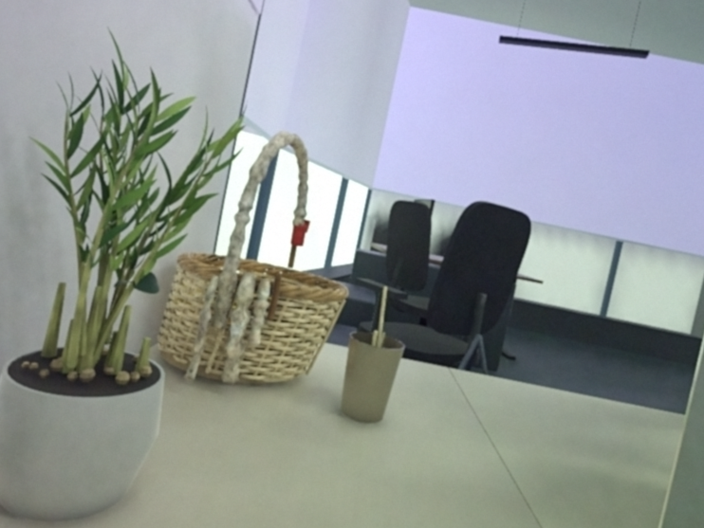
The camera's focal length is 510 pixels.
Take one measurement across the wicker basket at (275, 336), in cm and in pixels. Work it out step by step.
Physical size ≈ 23.7 cm
Edge pixels: (212, 378), (308, 185)
Size in pixels = √((308 - 212)² + (378 - 185)²) = 216 px
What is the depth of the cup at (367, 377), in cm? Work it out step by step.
Physical size ≈ 4.7 cm
Edge pixels: (344, 372), (393, 383)
Size in pixels = √((393 - 344)² + (383 - 372)²) = 50 px
Depth = focal length · physical size / size in pixels = 510 · 4.7 / 50 = 47.9 cm
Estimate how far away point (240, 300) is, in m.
0.448
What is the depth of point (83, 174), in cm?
36.2
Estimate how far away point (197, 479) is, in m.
0.325
